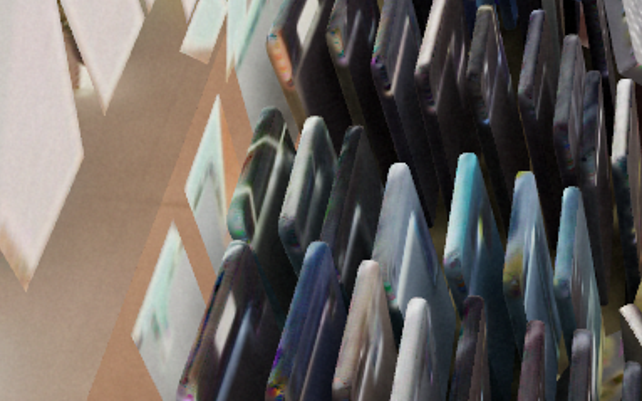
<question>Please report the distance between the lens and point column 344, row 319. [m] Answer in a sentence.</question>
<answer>Point column 344, row 319 appears at a camera distance of 0.553 m.</answer>
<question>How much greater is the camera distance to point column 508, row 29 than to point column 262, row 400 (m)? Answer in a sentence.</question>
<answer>Taking point column 262, row 400 as the reference, point column 508, row 29 is farther away by 0.298 m.</answer>
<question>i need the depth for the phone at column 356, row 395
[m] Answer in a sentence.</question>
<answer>From the lens, the phone at column 356, row 395 is about 0.491 m away.</answer>
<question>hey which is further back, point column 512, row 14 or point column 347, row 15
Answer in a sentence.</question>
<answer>Between point column 512, row 14 and point column 347, row 15, the more distant from the lens is point column 512, row 14.</answer>
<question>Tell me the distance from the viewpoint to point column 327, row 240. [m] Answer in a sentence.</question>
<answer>Looking through the camera, point column 327, row 240 is about 0.539 m away.</answer>
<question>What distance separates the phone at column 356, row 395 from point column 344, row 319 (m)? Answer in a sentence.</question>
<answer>The estimated distance from point column 344, row 319 to the phone at column 356, row 395 is 0.067 m.</answer>
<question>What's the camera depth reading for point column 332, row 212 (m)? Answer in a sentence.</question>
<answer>Point column 332, row 212 has a depth from the camera of 0.550 m.</answer>
